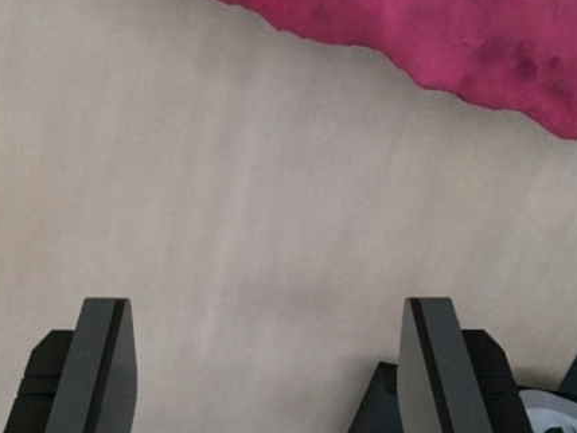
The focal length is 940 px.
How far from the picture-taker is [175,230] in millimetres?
332

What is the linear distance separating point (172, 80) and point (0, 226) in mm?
83

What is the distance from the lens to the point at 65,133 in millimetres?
308

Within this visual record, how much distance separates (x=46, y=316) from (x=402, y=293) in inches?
5.29

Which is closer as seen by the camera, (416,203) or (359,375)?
(416,203)

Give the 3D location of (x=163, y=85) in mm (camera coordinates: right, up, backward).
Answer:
(-40, 42, -301)

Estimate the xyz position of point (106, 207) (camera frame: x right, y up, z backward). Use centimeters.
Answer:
(-6.3, 0.3, -32.5)

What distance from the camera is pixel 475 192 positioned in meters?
0.33

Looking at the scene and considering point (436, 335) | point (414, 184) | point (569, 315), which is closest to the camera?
point (436, 335)

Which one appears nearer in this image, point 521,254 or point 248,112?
point 248,112

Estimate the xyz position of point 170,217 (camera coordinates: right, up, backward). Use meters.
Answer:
(-0.042, 0.000, -0.329)

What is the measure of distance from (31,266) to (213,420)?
0.336 feet

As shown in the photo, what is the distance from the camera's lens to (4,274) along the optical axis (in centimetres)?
33.7

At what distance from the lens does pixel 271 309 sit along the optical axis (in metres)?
0.35

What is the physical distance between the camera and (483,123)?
0.32 meters

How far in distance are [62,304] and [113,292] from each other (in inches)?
0.78

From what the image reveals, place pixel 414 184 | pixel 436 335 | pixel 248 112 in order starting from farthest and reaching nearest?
pixel 414 184, pixel 248 112, pixel 436 335

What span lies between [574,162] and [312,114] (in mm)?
95

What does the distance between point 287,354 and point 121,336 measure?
230 mm

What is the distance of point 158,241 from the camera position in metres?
0.33

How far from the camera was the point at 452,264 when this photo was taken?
1.148 ft

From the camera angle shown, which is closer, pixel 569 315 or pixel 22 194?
pixel 22 194

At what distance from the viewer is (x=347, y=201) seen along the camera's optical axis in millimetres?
331
